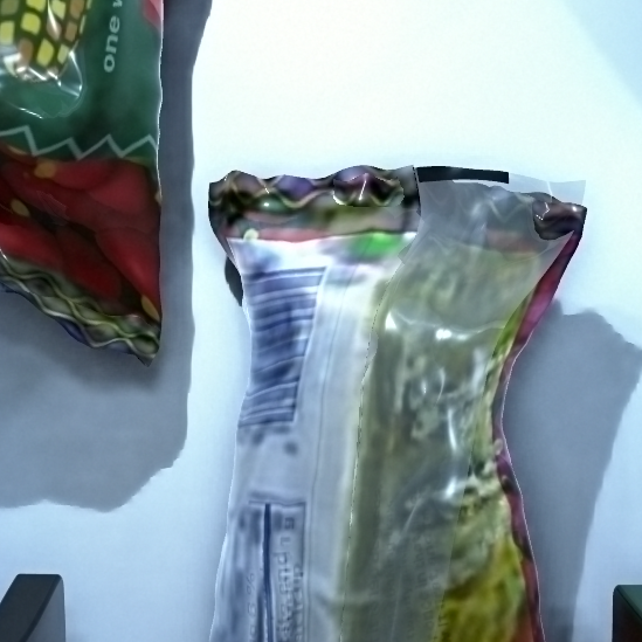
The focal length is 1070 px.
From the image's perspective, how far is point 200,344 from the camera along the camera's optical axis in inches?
8.65

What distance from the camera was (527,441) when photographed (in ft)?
0.677

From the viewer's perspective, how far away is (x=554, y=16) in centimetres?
21.7

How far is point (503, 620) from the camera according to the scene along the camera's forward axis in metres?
0.184

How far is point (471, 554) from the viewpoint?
17.7cm

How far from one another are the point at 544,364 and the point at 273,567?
6.7cm

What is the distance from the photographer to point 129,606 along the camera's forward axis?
216 mm

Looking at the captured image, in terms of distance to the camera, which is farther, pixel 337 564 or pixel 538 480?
pixel 538 480

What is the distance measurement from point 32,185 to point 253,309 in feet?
0.147

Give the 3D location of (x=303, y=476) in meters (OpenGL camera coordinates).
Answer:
(-0.003, -0.025, -0.176)

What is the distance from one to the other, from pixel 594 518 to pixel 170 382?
0.286 feet

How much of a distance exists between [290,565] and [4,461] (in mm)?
80

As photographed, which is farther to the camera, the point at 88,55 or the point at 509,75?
the point at 509,75

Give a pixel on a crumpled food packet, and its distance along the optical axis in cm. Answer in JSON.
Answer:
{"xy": [394, 611], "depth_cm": 16.2}

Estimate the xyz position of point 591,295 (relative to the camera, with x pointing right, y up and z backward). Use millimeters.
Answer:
(52, 5, -208)

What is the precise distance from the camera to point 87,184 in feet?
0.634

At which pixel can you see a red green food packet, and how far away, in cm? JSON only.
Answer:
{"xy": [56, 175], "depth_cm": 19.0}

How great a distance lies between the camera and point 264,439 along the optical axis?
182 mm

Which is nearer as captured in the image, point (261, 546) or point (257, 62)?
point (261, 546)
